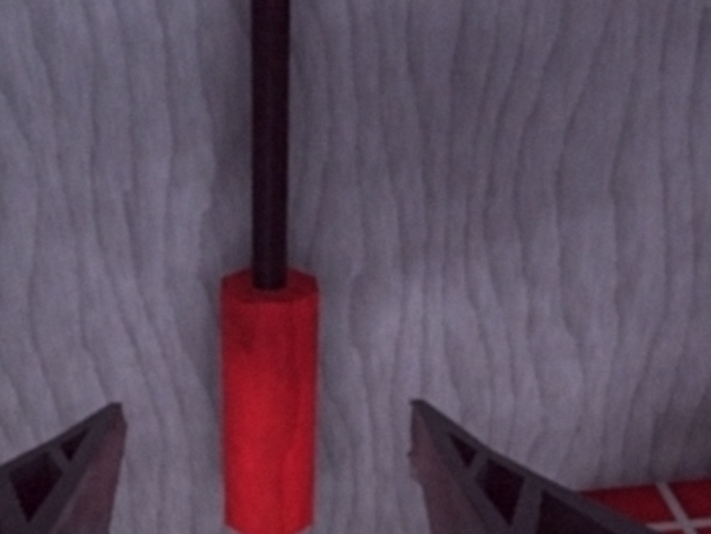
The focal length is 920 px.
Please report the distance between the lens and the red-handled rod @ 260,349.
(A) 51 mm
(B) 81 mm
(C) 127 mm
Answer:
C
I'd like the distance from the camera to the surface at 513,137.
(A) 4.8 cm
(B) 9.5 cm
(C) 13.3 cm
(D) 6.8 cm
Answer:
C
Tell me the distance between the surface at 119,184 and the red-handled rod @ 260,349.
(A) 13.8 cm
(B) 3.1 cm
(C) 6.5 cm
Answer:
B
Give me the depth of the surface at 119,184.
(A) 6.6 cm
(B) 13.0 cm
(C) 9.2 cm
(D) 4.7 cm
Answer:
B
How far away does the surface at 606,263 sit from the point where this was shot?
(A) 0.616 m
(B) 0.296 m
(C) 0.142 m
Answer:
C
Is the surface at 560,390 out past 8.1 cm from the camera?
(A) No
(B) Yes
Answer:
B
